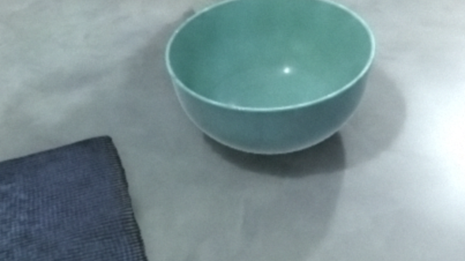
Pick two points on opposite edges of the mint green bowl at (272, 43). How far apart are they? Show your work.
True span ≈ 14.5 cm
Edge pixels: (169, 73), (370, 73)
Span in pixels = 370 − 169 = 201 px
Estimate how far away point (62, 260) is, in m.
0.442
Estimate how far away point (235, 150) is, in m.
0.510
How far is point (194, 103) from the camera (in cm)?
46.0
